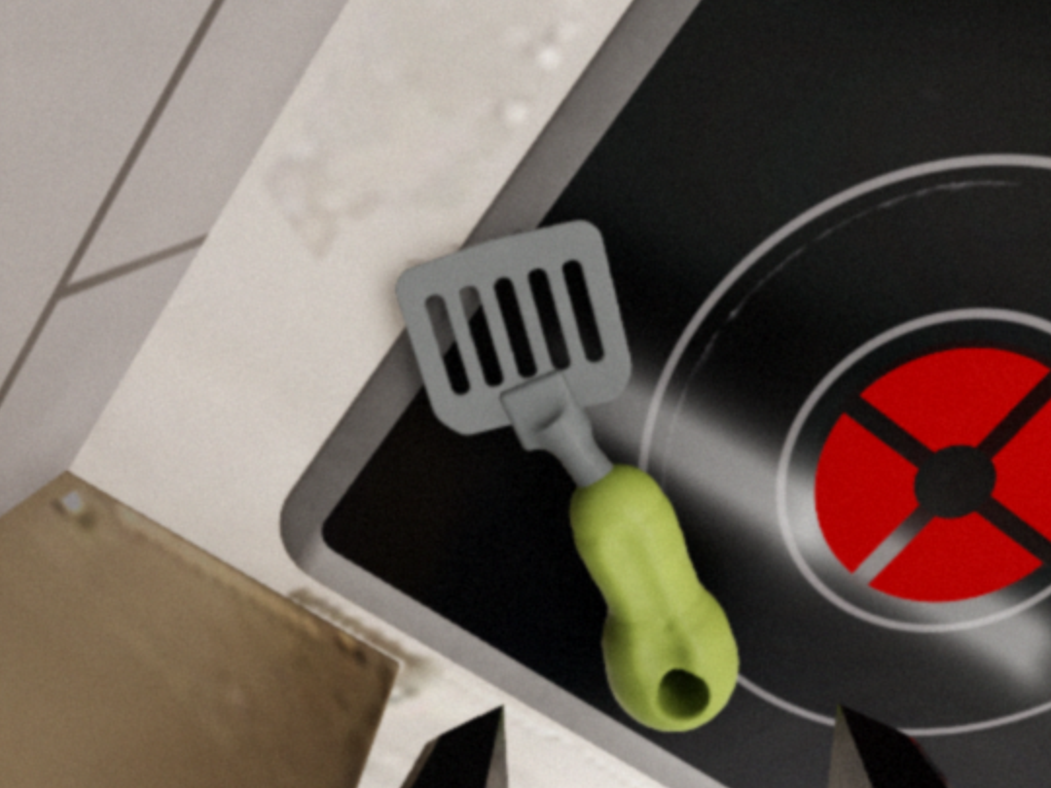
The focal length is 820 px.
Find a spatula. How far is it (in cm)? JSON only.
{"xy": [689, 633], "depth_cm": 13.3}
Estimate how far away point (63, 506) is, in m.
0.137
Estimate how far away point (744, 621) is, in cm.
15.5
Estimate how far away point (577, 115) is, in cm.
12.4
